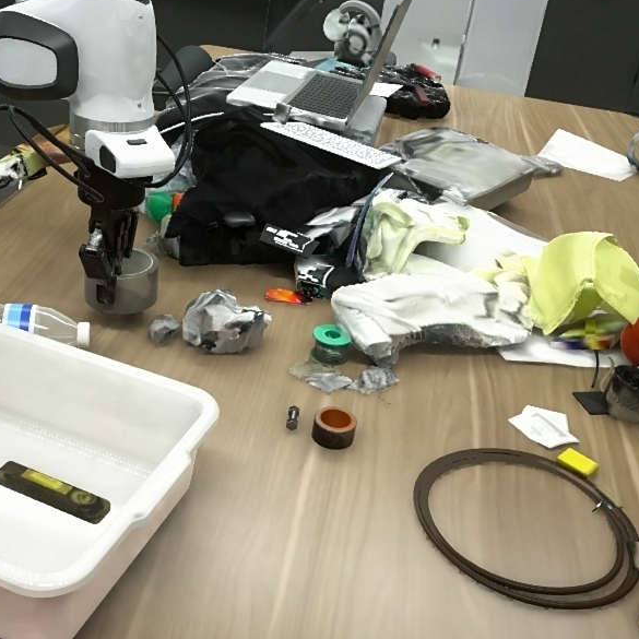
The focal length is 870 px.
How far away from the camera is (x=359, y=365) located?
41.60 inches

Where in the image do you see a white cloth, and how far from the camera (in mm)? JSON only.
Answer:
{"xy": [487, 304], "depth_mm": 1141}

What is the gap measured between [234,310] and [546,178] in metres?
0.994

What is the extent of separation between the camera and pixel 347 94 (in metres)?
1.693

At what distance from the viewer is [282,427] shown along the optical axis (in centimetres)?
92.4

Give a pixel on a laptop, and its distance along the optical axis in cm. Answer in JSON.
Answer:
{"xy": [333, 111], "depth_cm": 157.4}

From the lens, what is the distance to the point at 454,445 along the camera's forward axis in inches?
37.14

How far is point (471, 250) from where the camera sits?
1.307 meters

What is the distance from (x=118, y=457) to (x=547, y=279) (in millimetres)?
622

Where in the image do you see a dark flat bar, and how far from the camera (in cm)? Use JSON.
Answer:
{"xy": [87, 512], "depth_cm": 75.0}

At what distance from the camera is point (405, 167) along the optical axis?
4.793 ft

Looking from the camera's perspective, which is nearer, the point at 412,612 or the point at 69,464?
the point at 412,612

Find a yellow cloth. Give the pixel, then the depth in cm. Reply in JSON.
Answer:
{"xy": [605, 268], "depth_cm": 111.5}

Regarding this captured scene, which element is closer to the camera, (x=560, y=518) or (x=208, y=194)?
(x=560, y=518)

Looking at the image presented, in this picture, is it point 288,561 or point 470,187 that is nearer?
point 288,561

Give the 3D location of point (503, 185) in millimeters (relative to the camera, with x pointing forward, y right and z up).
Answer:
(1478, 310, 228)

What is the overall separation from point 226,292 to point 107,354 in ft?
0.533

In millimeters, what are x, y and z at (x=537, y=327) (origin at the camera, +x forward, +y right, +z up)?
(1172, 291, -10)

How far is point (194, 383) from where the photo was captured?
38.18 inches

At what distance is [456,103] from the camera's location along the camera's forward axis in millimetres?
2256

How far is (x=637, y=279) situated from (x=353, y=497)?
55.8 cm
